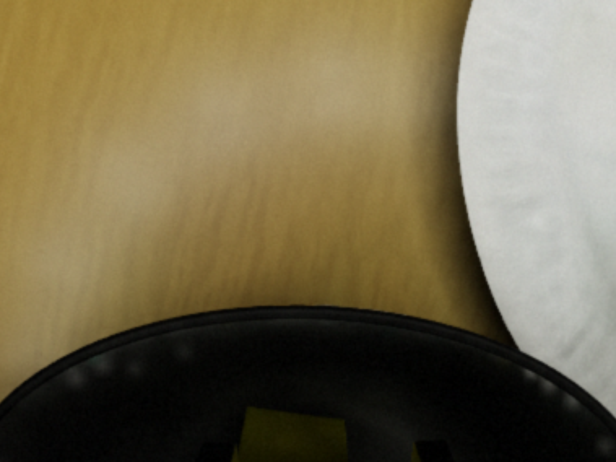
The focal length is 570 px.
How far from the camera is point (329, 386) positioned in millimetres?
155

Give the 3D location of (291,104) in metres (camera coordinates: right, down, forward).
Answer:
(-0.005, -0.037, 0.162)

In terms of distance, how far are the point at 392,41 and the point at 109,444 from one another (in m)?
0.146

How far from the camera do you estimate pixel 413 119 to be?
0.533ft

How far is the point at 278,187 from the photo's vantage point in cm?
16.3

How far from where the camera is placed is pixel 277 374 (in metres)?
0.153

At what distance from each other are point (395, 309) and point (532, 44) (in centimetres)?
8.8

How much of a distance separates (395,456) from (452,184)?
8.4 centimetres

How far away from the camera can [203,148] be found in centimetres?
16.3

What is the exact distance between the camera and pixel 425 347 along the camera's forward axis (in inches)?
5.15

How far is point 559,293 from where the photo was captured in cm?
15.0

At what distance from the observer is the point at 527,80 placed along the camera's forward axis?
152 millimetres

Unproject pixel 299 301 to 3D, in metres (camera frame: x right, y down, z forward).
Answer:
(-0.002, 0.021, 0.165)

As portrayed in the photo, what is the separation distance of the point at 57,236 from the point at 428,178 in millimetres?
114

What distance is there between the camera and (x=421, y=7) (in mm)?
161

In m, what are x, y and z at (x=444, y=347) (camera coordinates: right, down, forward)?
(0.031, 0.027, 0.125)

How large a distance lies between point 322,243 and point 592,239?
0.084 meters
